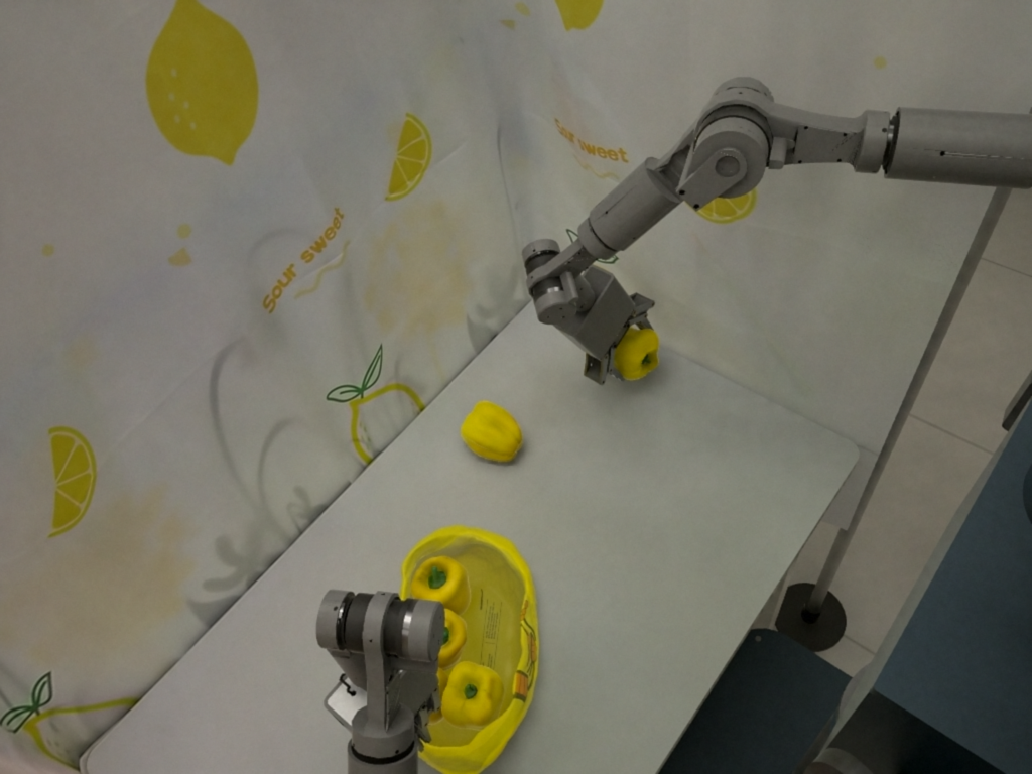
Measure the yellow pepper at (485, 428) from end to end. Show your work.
True span ≈ 9.3 cm
Edge pixels: (467, 416), (518, 450)
Apparent span = √((518 − 467)² + (450 − 416)²) = 61 px
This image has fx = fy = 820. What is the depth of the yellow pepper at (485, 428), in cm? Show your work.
Distance = focal length × true span / apparent span = 820 × 9.3 / 61 = 125.0 cm
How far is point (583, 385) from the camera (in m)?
1.29
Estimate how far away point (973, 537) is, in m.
0.53
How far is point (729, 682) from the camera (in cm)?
146.9
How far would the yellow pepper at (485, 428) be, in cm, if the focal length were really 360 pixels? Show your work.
Distance = focal length × true span / apparent span = 360 × 9.3 / 61 = 54.9 cm
